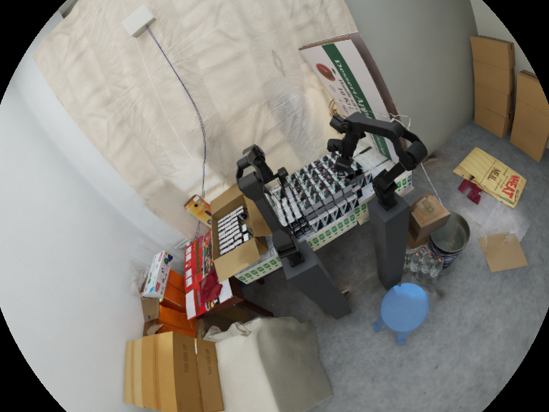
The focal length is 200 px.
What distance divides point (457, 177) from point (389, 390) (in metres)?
2.028

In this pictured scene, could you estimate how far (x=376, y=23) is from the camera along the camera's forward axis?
3.021 ft

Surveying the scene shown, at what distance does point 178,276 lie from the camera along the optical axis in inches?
48.43

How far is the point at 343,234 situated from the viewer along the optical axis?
6.143 feet

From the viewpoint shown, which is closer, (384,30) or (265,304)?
(384,30)

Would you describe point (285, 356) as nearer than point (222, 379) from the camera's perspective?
No

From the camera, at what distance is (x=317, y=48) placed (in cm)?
72.7

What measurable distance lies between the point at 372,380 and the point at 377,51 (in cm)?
240.3

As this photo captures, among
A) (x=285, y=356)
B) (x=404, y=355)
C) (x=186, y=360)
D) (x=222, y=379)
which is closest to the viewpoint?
(x=186, y=360)

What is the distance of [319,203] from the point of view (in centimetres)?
89.7

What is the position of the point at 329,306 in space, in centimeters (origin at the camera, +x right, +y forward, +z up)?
(34.6, 112.1, -62.7)

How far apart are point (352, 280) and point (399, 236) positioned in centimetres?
85.6

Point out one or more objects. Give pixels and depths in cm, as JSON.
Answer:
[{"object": "yellow sack", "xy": [480, 175], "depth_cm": 125.5}, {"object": "off-white block", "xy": [292, 366], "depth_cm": 84.7}, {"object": "open brown carton", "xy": [231, 202], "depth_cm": 126.0}]

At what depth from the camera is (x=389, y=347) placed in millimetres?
1030

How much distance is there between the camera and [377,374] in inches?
36.86

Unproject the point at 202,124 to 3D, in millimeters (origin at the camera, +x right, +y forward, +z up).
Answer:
(-390, 988, 441)

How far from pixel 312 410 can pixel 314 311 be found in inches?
34.35

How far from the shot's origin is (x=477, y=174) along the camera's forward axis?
4.217ft
